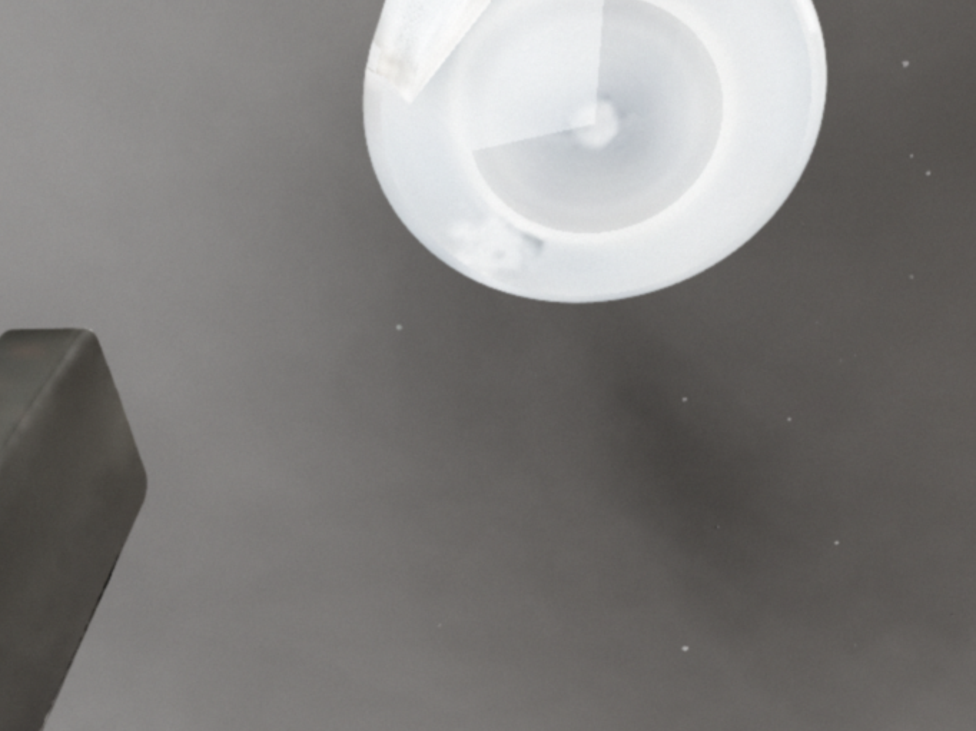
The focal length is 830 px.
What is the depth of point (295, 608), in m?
0.235
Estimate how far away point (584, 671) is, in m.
0.254
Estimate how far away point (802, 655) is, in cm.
25.1
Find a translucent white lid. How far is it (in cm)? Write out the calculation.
Position in the image: (594, 57)
Opposite edges: (376, 29), (824, 106)
Apparent size = sqrt((824 - 376)**2 + (106 - 29)**2) = 455 px
True size ~ 5.9 cm
Distance from the camera = focal length * true size / apparent size = 830 * 5.9 / 455 = 10.8 cm
